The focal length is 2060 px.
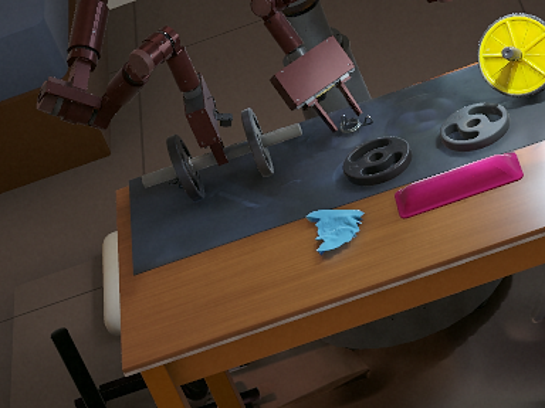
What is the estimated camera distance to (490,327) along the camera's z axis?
4.890 metres

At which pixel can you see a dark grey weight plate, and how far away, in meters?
(382, 150), 4.219 meters

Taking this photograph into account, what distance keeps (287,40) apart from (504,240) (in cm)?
75.2

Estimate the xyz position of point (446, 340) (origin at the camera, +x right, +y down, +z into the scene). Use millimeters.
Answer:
(414, 326, 4908)

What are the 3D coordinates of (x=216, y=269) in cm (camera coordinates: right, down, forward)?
(-11.2, 13.2, 411.7)

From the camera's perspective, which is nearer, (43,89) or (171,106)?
(43,89)

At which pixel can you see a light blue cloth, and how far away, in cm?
(332, 221), 409.8 cm

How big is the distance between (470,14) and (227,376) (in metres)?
1.877

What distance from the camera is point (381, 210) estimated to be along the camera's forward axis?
4.088 metres

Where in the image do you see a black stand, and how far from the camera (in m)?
(67, 350), 4.906 m

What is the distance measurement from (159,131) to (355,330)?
152.9 cm

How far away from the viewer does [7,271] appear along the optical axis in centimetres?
585.1

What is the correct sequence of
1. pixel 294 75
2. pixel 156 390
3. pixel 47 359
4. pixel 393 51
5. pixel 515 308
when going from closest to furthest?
pixel 156 390
pixel 294 75
pixel 515 308
pixel 47 359
pixel 393 51

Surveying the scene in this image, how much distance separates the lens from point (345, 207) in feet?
13.583

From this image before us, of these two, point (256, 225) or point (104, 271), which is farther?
point (104, 271)

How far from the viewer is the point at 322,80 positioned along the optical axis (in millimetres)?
4347

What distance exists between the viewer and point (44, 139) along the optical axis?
20.130ft

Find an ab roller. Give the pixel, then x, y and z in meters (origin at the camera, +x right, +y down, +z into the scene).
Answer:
[508, 54], at (0.470, -0.298, 4.100)

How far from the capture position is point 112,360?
5.314 m

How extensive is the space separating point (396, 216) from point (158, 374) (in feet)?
1.839

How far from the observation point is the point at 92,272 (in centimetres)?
568.9
